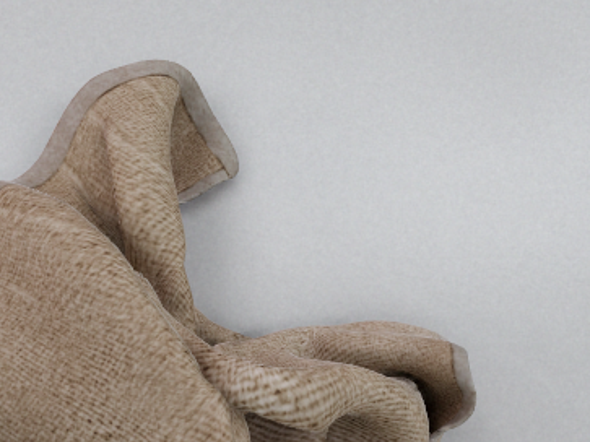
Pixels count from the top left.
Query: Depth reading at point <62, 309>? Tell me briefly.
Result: Point <62, 309> is at a depth of 240 mm.
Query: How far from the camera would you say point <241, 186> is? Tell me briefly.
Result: The camera is separated from point <241, 186> by 376 mm.
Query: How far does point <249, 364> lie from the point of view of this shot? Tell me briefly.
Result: From the viewpoint of this photo, point <249, 364> is 231 mm away.
